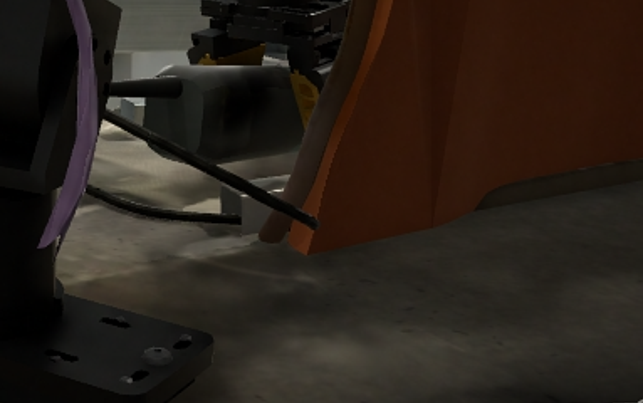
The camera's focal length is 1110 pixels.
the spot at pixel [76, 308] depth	481 mm
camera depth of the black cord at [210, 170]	565 mm
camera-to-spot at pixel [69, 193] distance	349 mm
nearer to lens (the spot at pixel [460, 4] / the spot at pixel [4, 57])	the spot at pixel [4, 57]
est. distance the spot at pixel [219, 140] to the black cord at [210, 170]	140 mm
